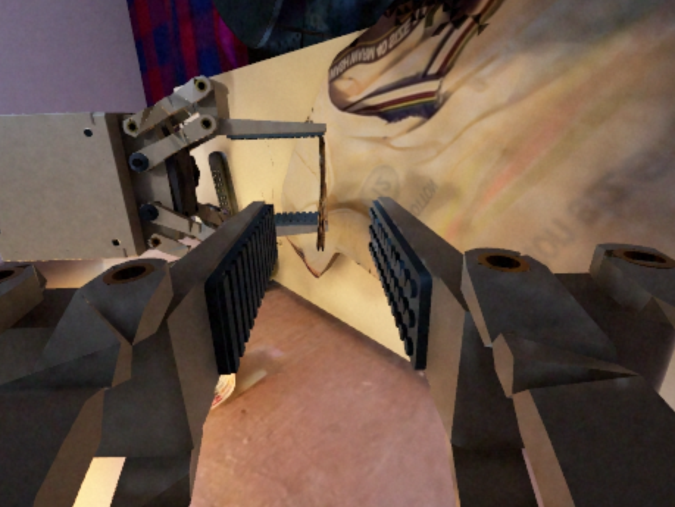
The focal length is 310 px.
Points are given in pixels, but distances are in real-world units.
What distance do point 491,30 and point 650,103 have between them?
0.357ft

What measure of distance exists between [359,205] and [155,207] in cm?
21.9

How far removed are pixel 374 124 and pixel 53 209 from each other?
0.272m

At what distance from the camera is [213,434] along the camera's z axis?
1.046 ft

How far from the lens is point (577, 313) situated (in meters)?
0.031

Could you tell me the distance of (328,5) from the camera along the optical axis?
1118 millimetres

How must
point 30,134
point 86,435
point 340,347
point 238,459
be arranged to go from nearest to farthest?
point 86,435
point 30,134
point 238,459
point 340,347

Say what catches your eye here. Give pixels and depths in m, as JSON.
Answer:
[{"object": "black remote control", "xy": [228, 200], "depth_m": 0.575}]

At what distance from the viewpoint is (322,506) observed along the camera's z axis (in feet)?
0.884

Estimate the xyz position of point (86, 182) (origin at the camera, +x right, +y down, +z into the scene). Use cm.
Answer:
(-13.6, -4.1, 15.5)

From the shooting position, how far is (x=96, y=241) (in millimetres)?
169

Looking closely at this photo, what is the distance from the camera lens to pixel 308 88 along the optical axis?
366 mm

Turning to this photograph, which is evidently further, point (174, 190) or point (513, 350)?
point (174, 190)

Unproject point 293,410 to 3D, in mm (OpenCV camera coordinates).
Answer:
(-48, 158, 344)

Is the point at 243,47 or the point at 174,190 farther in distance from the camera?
the point at 243,47

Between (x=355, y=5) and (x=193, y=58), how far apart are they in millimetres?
793

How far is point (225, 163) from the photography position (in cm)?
56.3

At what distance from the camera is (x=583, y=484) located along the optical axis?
1.8 cm
